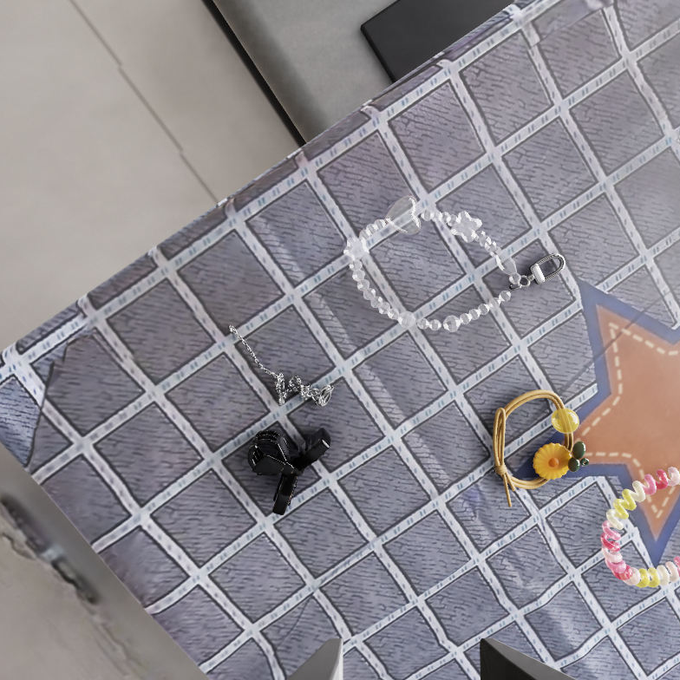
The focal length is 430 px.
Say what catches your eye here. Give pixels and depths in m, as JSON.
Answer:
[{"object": "clear bead strand", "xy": [409, 222], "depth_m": 0.197}, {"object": "yellow hair tie", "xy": [550, 457], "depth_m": 0.221}, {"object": "silver chain necklace", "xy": [299, 383], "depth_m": 0.212}]

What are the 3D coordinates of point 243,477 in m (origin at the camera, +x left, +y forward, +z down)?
(0.048, 0.225, 0.069)

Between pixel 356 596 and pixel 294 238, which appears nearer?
pixel 294 238

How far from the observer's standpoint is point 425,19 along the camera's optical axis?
1.775ft

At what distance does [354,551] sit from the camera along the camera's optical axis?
233mm

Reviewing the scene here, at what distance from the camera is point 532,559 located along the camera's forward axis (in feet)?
0.783

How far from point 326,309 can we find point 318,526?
0.114m

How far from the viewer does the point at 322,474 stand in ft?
0.741

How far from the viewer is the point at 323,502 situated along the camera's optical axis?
9.03 inches

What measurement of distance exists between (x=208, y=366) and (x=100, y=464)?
7.0 centimetres

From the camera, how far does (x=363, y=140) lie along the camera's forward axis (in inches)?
7.63

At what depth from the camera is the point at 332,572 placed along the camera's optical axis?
0.772 ft

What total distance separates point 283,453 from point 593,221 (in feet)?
0.620

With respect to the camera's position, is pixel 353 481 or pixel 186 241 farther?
pixel 353 481

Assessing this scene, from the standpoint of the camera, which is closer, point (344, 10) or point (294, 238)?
point (294, 238)

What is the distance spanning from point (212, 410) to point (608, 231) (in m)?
0.217

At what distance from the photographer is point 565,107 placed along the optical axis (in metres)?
0.197

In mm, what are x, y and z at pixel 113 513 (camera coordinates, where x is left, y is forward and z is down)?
(111, 222, 84)
